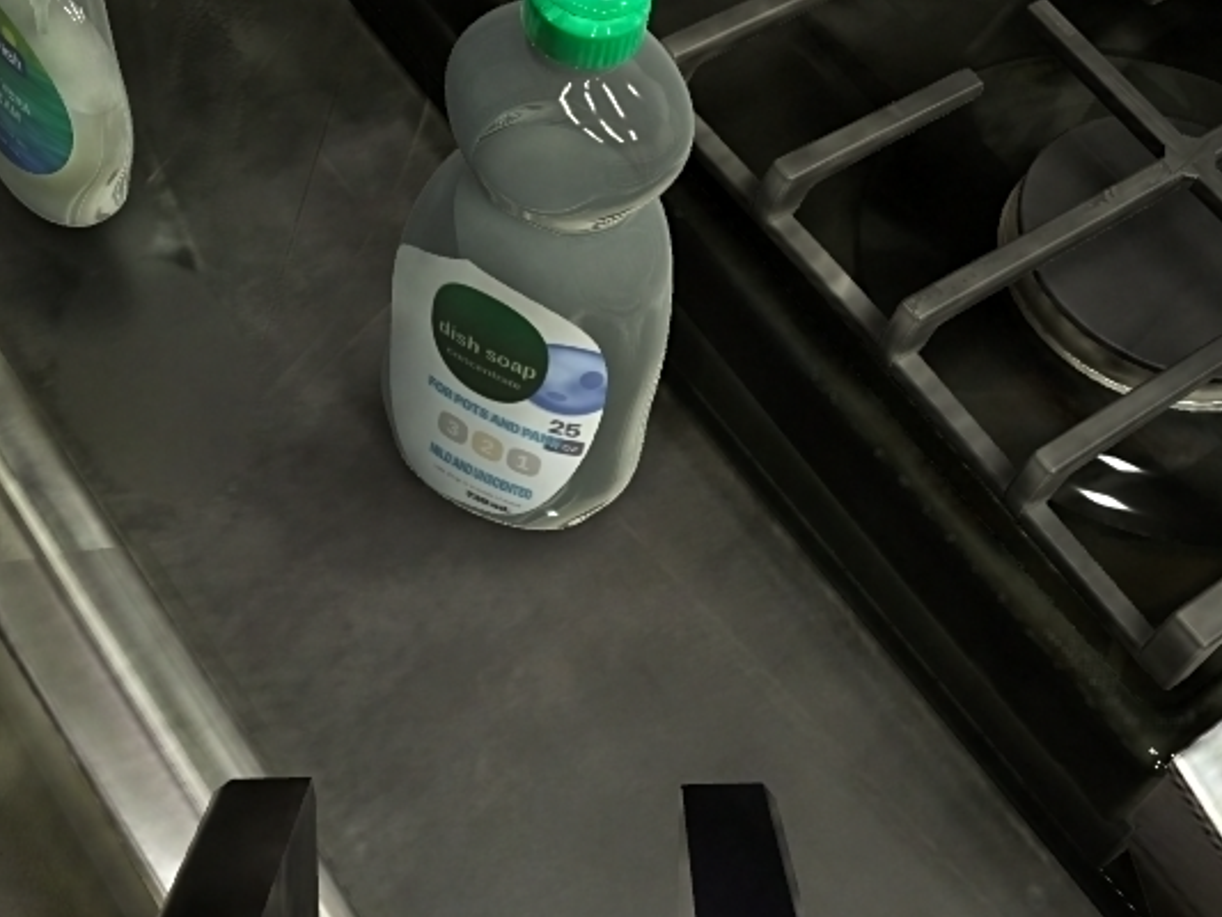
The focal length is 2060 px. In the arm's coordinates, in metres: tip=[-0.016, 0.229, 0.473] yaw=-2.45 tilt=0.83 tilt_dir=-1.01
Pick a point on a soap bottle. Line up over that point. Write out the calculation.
Soap bottle: at (546, 303)
Going straight down, the gripper lands: below the picture
Gap right in the picture ≈ 0.033 m
Gap up in the picture ≈ 0.265 m
Picture right, in the arm's axes = (cos(yaw), sin(yaw)) = (cos(-2.45), sin(-2.45)) = (-0.770, -0.638)
Picture up, in the arm's axes = (-sin(yaw), cos(yaw)) = (0.638, -0.770)
Move = gap right · picture right + gap up · picture up = 0.033 · (-0.770, -0.638) + 0.265 · (0.638, -0.770) = (0.144, -0.225) m
Goal = tip + move = (-0.016, 0.229) + (0.144, -0.225) = (0.128, 0.004) m
Length of the move = √(0.144² + (-0.225)²) = 0.267 m
Lined up already (within 0.02 m)? 0.267 ≥ 0.02, so no
